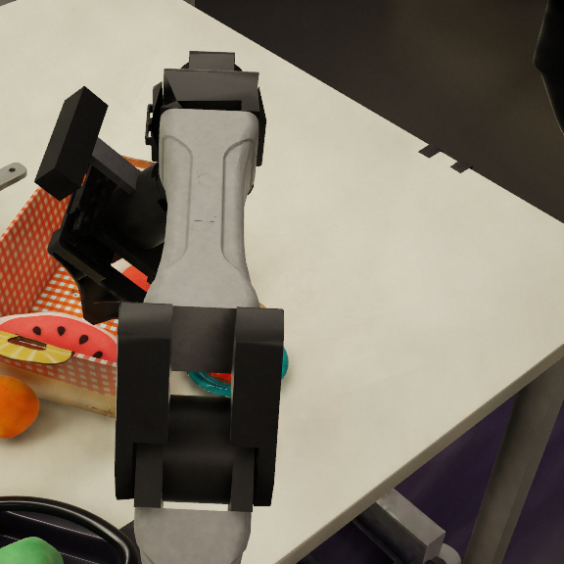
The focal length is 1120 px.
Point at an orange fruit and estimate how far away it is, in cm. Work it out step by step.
Position in the image: (7, 401)
Opposite edges: (6, 376), (6, 438)
Size in the image = 438 - 376 = 62 px
Physical size: about 5.5 cm
Depth = focal length * physical size / size in the image = 1120 * 5.5 / 62 = 99.4 cm
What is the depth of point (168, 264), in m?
0.64
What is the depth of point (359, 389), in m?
1.06
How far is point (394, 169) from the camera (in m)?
1.32
